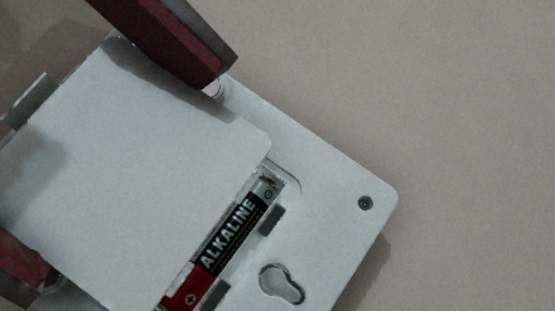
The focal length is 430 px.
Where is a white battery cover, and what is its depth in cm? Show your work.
Pixel: (76, 170)
Opposite edges: (18, 99), (207, 236)
Span in pixels = sqrt((207 - 18)**2 + (236 - 99)**2) = 233 px
True span ~ 5.7 cm
Distance = focal length * true span / span in pixels = 430 * 5.7 / 233 = 10.5 cm
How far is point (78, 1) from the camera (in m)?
0.166
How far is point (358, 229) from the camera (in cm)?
11.7
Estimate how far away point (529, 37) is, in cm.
17.4
